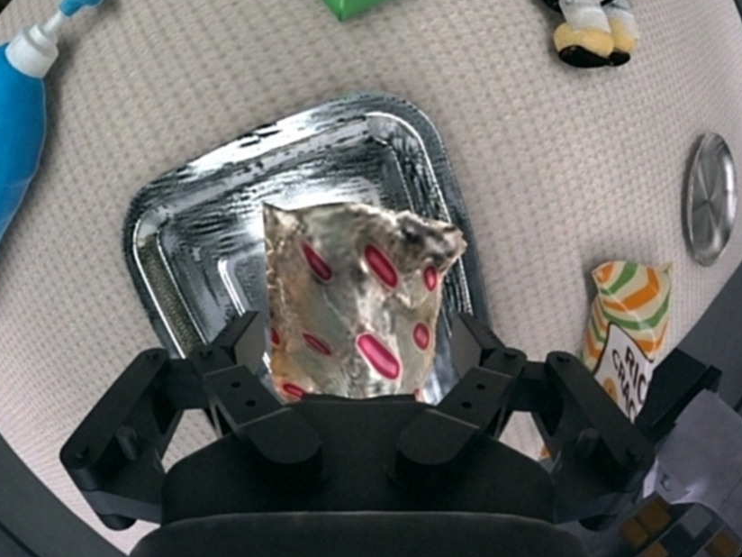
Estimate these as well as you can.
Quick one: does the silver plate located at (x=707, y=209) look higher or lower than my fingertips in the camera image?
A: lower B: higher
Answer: B
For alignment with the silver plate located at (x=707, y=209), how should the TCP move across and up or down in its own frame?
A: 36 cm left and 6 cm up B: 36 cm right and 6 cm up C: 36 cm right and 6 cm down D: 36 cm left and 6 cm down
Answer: B
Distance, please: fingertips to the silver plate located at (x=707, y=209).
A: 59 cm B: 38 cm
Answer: B
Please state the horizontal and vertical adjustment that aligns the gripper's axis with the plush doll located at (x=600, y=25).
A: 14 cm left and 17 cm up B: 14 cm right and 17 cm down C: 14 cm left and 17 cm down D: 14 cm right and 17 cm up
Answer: D
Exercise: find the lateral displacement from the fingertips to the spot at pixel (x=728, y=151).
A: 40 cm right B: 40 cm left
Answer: A
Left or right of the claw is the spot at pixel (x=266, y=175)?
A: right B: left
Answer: B
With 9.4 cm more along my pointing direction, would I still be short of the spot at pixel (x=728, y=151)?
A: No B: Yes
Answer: A
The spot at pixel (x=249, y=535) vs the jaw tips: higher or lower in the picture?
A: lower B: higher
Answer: A
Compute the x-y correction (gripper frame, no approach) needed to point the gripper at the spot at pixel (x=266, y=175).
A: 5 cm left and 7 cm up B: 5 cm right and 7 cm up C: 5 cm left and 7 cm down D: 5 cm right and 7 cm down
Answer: A
